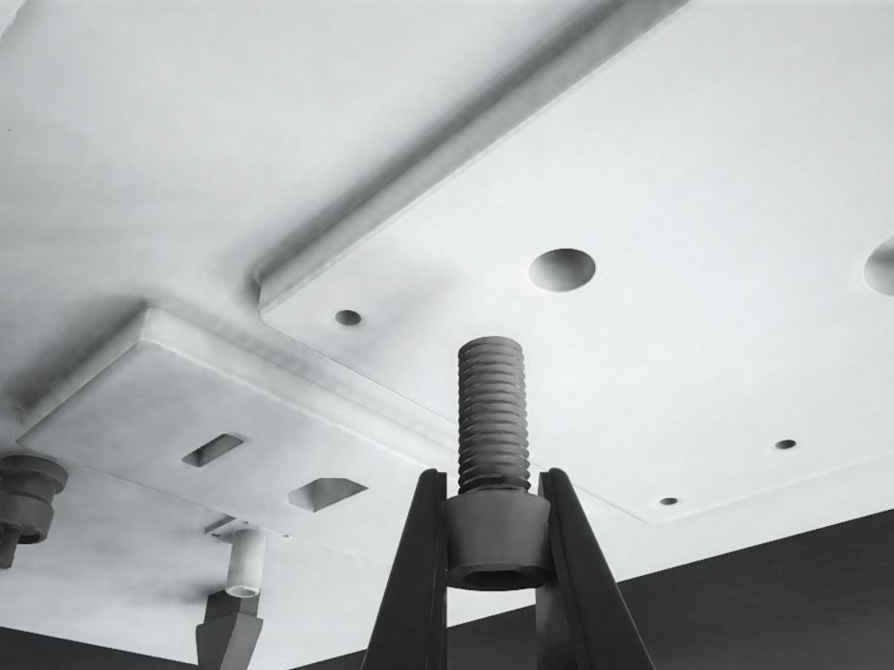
Q1. Quick one: lateral offset from the jaws to the gray angular block at (236, 627)? No need to be exact.
A1. left by 7 centimetres

Q2. Compute the distance along the gripper's forward axis from the finger tips to the gray angular block at (236, 627). No need to be exact.
A2. 8 centimetres

